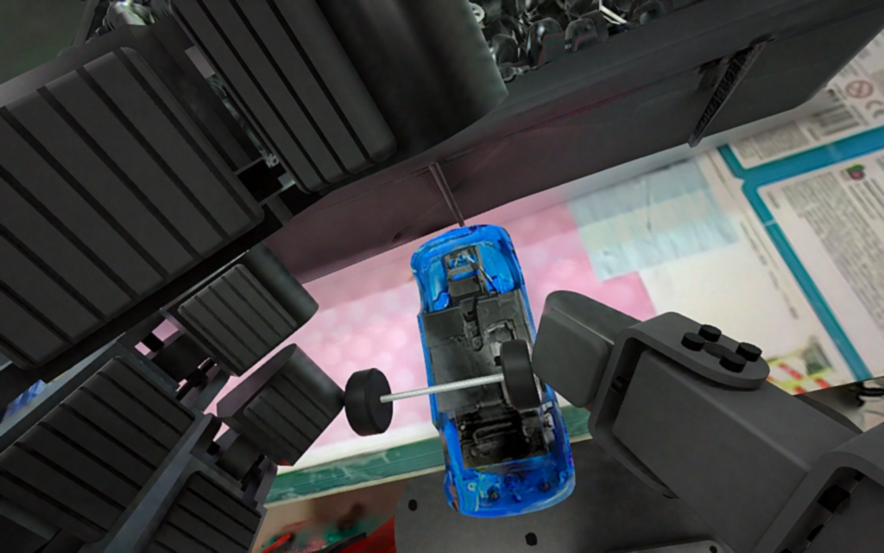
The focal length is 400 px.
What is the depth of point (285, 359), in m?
0.110
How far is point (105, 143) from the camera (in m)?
0.039
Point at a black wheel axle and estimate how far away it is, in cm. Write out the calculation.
Pixel: (369, 409)
Edge pixels: (345, 409), (532, 372)
Size in the image = sqrt((532 - 345)^2 + (409 - 372)^2) = 191 px
True size ≈ 5.5 cm
Depth = focal length * true size / size in the image = 400 * 5.5 / 191 = 11.5 cm
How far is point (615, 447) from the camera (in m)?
0.093
